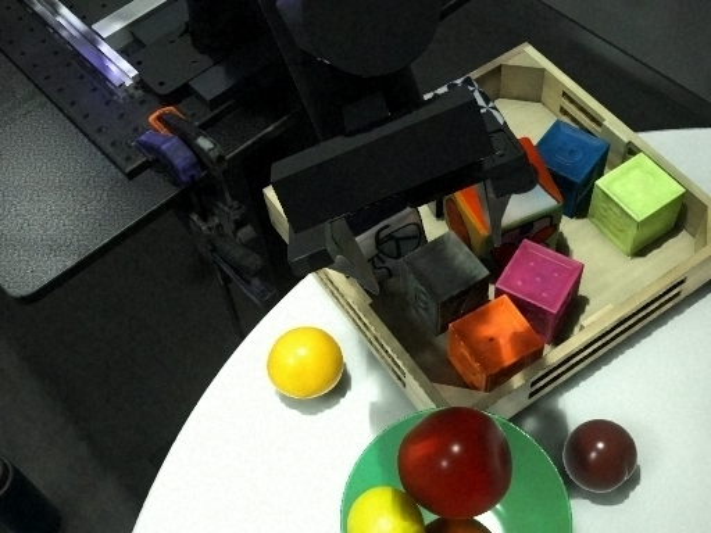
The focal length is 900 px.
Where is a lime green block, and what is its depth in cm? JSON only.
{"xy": [642, 211], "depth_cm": 74.8}
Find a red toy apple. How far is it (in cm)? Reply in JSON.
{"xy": [458, 471], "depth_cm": 57.9}
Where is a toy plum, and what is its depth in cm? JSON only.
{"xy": [601, 442], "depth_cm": 64.5}
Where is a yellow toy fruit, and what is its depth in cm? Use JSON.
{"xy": [292, 371], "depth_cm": 69.9}
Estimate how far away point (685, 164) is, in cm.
84.0
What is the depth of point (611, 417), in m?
0.709
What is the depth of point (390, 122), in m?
0.375
